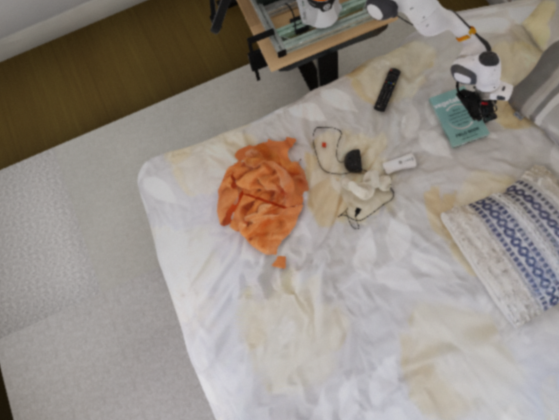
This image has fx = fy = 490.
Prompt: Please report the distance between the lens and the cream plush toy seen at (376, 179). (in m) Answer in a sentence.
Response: The photo places the cream plush toy seen at (376, 179) at a depth of 1.92 m.

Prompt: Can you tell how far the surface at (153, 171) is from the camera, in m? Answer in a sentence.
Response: In camera coordinates, the surface at (153, 171) has a depth of 2.11 m.

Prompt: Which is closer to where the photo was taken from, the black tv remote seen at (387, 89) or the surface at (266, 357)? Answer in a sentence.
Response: When the black tv remote seen at (387, 89) and the surface at (266, 357) are compared by distance to the camera, the closer is the surface at (266, 357).

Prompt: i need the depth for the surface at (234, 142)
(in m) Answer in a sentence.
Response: The depth of the surface at (234, 142) is 2.12 m.

